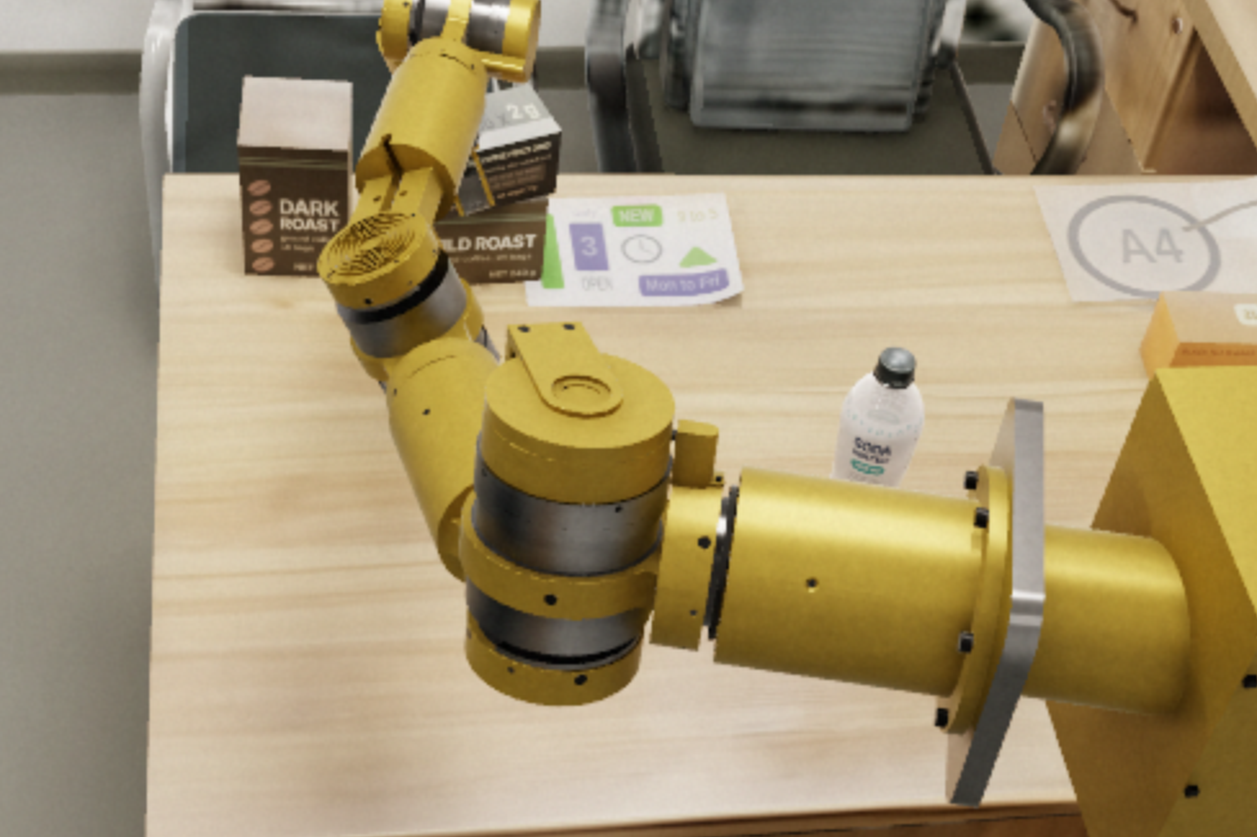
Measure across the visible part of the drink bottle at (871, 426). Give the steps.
Actual span ≈ 6.5 cm
Opposite edges: (840, 421), (919, 435)
Span in pixels = √((919 − 840)² + (435 − 421)²) = 80 px
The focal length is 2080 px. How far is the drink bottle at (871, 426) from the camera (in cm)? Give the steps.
Depth = focal length × actual span / span in pixels = 2080 × 6.5 / 80 = 169.0 cm
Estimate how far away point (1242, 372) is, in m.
1.056
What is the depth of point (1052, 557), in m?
1.028
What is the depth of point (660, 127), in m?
2.683
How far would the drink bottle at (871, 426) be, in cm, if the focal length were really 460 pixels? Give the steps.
Depth = focal length × actual span / span in pixels = 460 × 6.5 / 80 = 37.4 cm
